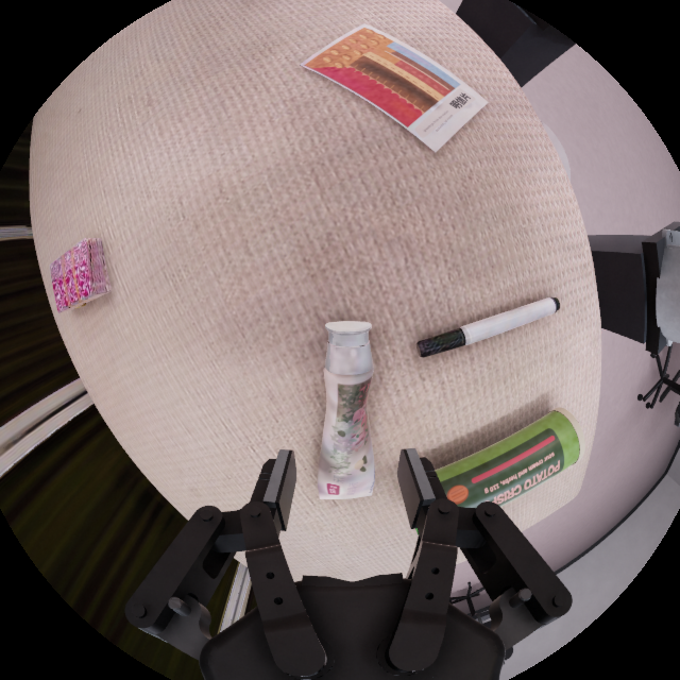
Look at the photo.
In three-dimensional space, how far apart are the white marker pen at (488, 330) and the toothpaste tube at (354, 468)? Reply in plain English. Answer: distance from the white marker pen at (488, 330) to the toothpaste tube at (354, 468) is roughly 15.4 centimetres
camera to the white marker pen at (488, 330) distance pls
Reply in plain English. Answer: From the viewpoint of this photo, the white marker pen at (488, 330) is 18.1 centimetres away.
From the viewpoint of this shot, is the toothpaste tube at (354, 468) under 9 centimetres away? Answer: Nope.
